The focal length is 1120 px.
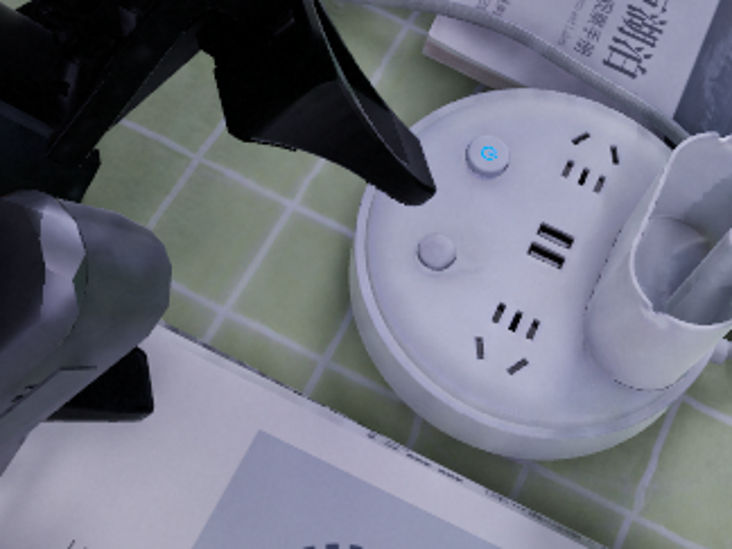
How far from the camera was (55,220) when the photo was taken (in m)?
0.16

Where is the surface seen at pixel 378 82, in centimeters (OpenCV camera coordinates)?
(0.5, -7.6, 44.1)

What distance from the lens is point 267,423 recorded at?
1.181 ft

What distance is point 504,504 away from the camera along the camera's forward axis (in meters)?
0.36

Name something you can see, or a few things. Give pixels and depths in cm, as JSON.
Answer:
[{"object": "lamp cord", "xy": [455, 10], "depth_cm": 43.3}, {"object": "white desk lamp", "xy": [493, 297], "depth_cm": 37.5}]

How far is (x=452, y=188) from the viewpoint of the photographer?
390 millimetres

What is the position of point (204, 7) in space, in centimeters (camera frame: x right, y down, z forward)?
(-3.1, -5.1, 21.8)

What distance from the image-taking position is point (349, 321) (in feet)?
1.31

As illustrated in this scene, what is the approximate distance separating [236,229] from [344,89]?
191 mm

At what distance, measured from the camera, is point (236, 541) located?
34.6cm

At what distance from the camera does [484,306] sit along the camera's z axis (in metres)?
0.37

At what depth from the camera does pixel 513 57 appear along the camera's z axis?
1.423 ft
